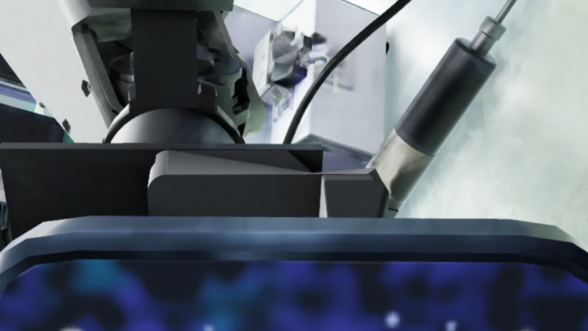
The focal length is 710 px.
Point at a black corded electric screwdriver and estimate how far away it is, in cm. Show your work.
Pixel: (437, 98)
Endpoints: (426, 80), (467, 109)
Size in pixels = √((467 - 426)² + (109 - 80)²) = 50 px
Real size ≈ 3.2 cm
Distance from the camera = focal length · real size / size in pixels = 710 · 3.2 / 50 = 45.4 cm
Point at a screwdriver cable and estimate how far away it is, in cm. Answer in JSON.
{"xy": [319, 81], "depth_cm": 48.2}
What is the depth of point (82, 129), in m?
0.325
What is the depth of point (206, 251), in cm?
7.8
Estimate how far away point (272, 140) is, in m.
0.541
